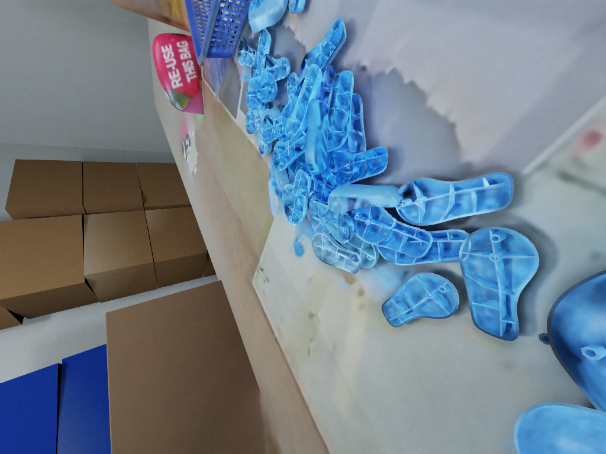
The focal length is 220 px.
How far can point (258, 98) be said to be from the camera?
351mm

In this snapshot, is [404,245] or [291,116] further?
[291,116]

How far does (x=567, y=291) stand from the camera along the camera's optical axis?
0.358ft

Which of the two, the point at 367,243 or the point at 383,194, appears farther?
the point at 367,243

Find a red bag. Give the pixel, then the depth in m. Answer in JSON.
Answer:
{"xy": [187, 76], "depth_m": 0.587}

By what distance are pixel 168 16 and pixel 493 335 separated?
0.853 metres

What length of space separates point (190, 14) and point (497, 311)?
25.45 inches

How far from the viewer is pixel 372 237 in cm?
20.4

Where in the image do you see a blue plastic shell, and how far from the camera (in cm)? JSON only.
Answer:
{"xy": [497, 292], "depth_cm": 14.6}

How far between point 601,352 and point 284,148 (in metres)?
0.291

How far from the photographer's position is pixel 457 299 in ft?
0.517

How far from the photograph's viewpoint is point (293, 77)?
27.8cm

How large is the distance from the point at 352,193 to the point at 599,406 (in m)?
0.175

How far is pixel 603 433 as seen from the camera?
106 millimetres

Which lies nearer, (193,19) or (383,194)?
(383,194)

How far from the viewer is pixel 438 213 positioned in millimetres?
167

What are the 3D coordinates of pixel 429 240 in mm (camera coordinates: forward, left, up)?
(163, -96, -11)

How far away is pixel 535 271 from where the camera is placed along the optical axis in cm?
12.4

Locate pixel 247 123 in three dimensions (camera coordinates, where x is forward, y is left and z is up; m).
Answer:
(0.385, 0.100, 0.186)
